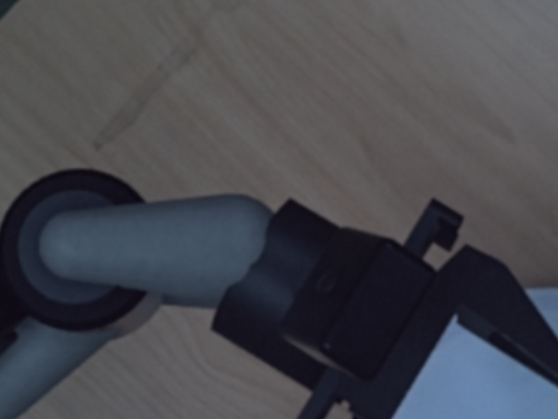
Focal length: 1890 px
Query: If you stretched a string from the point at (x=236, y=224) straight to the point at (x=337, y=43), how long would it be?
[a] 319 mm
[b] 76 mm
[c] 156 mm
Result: [a] 319 mm
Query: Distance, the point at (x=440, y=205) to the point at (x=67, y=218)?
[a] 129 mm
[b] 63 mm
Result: [a] 129 mm
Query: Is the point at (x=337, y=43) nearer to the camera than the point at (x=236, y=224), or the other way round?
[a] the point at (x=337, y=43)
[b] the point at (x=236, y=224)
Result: [b] the point at (x=236, y=224)
